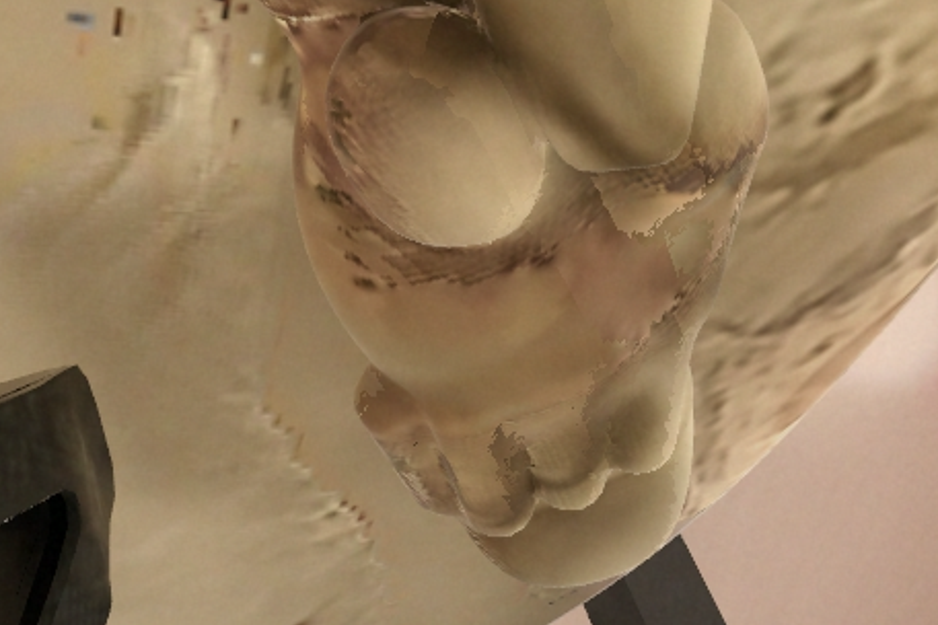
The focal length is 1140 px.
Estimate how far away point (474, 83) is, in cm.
11.6
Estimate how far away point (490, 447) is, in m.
0.17
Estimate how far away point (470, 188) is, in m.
0.12
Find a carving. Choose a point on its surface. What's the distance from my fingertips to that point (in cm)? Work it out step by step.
Where the fingertips would meet: pixel (566, 433), depth ≈ 10.3 cm
Carving: pixel (523, 305), depth ≈ 14.4 cm
Ahead = object depth − fingertip depth = 14.4 − 10.3 = 4.1 cm
Right of the fingertips ≈ -0.6 cm
Down from the fingertips ≈ -1.4 cm
Total distance = √(ahead² + right² + down²) = √(4.1² + (-0.6)² + (-1.4)²) = 4.4 cm
